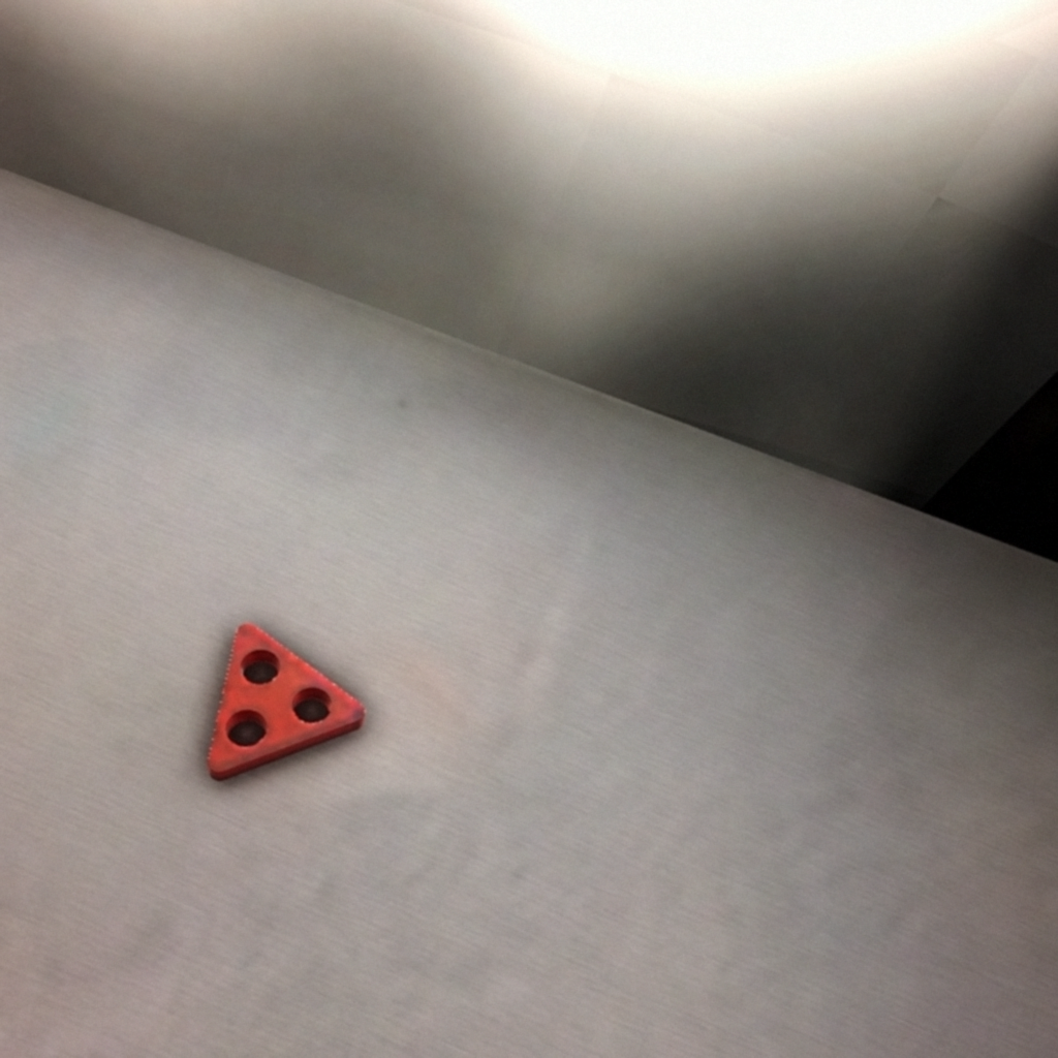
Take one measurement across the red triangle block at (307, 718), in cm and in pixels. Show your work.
Real span ≈ 4.6 cm
Endpoints: (221, 699), (357, 729)
Apparent span = √((357 − 221)² + (729 − 699)²) = 139 px
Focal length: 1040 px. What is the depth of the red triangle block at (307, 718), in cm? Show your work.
Distance from the camera = focal length × real span ÷ apparent span = 1040 × 4.6 ÷ 139 = 34.4 cm
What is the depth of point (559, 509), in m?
0.424
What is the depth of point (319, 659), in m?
0.367
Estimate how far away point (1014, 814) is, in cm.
39.0
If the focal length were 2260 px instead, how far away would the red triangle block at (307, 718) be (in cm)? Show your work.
Distance from the camera = focal length × real span ÷ apparent span = 2260 × 4.6 ÷ 139 = 74.8 cm
